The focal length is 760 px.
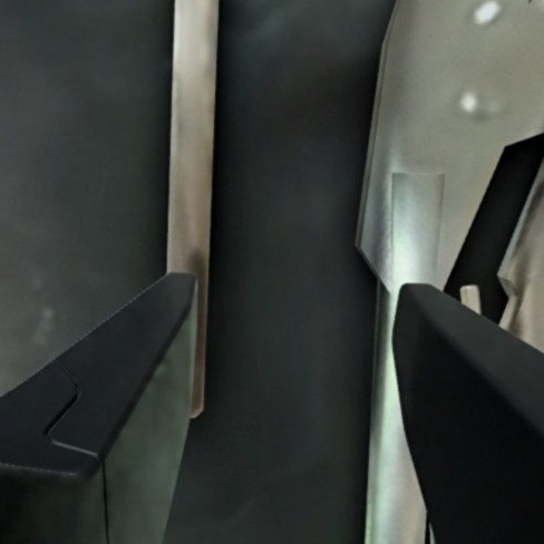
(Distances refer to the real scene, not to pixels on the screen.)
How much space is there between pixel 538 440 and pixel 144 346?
0.130ft

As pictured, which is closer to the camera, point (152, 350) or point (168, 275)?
point (152, 350)

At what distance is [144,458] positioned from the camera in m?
0.075

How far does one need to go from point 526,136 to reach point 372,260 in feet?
0.148

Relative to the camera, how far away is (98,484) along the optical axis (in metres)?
0.058

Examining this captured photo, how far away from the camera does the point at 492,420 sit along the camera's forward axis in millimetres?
78

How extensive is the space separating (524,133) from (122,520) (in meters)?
0.143

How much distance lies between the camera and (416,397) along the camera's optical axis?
98mm

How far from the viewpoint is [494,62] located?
0.177 m

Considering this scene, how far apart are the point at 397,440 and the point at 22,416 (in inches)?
5.36

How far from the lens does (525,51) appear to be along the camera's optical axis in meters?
0.176

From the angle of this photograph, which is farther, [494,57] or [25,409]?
[494,57]

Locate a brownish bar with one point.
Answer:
[194,117]

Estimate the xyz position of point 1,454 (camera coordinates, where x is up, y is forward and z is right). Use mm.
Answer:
(-14, 58, -21)

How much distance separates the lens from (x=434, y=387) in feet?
0.303

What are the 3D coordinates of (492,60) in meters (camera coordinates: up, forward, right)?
(0.048, 0.176, 0.050)

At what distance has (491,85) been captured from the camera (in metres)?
0.177
